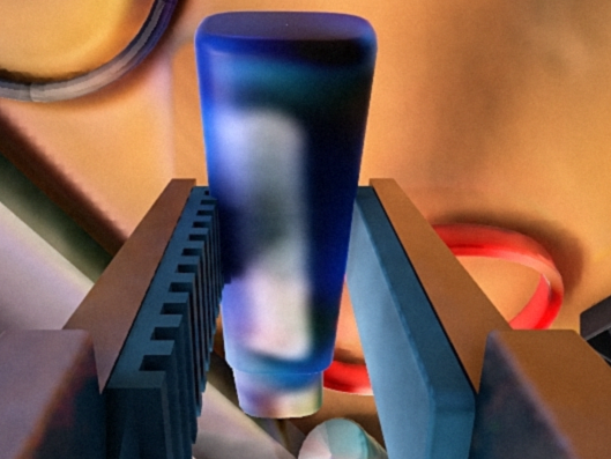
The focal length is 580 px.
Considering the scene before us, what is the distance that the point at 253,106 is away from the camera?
2.64 inches

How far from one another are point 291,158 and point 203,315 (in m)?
0.022

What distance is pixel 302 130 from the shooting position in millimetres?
69

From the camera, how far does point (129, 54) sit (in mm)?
109

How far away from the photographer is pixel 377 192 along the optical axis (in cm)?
8.0

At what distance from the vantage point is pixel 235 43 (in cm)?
6.3

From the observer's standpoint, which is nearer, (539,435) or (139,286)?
(539,435)

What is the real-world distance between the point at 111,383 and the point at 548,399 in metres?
0.028

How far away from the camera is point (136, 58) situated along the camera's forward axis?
0.110 meters

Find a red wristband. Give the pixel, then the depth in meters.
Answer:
[534,311], 0.162 meters

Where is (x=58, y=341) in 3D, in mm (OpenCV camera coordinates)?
(-15, 7, 35)

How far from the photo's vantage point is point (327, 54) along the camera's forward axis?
0.207 ft

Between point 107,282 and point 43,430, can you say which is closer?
point 43,430

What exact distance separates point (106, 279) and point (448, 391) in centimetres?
3.3

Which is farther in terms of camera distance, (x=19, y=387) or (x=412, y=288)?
(x=412, y=288)

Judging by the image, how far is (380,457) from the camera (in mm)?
197

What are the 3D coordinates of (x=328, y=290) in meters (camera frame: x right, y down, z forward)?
(0.003, 0.009, 0.089)

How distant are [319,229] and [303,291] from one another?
1.3 centimetres

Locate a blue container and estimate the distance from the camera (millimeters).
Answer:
(318, 65), 64 millimeters
